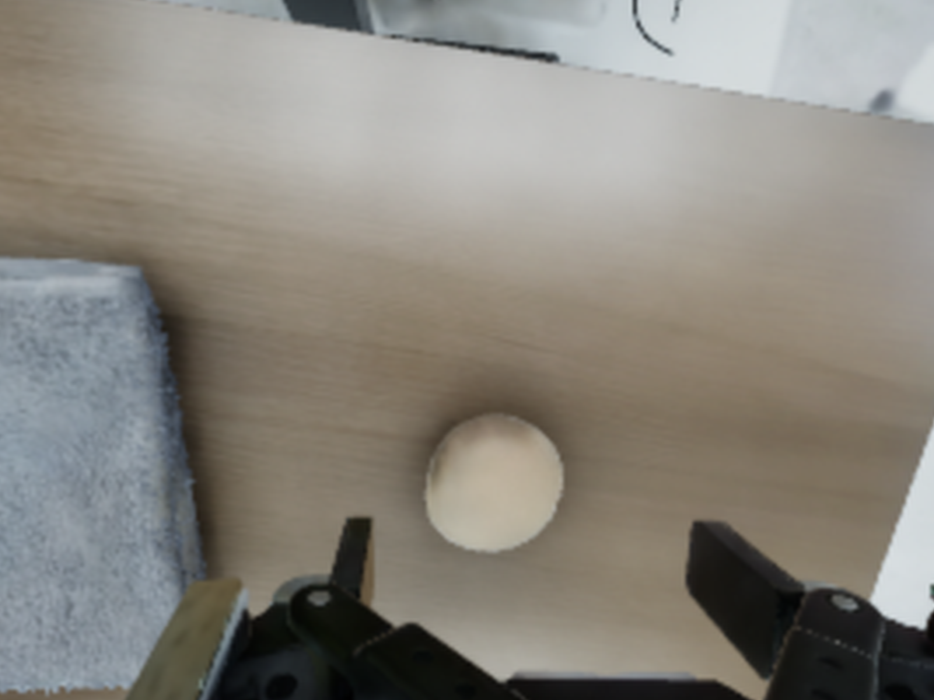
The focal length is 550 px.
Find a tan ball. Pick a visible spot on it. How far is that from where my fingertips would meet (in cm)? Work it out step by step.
Where the fingertips would meet: pixel (525, 530), depth ≈ 16.6 cm
Tan ball: pixel (467, 477), depth ≈ 19.3 cm
Ahead = object depth − fingertip depth = 19.3 − 16.6 = 2.7 cm
Right of the fingertips ≈ -1.4 cm
Down from the fingertips ≈ -1.1 cm
Distance = √(ahead² + right² + down²) = √(2.7² + (-1.4)² + (-1.1)²) = 3.2 cm
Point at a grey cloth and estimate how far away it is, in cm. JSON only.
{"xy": [43, 533], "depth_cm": 21.7}
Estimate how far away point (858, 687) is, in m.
0.079
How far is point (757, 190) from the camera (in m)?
0.203
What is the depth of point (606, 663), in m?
0.246
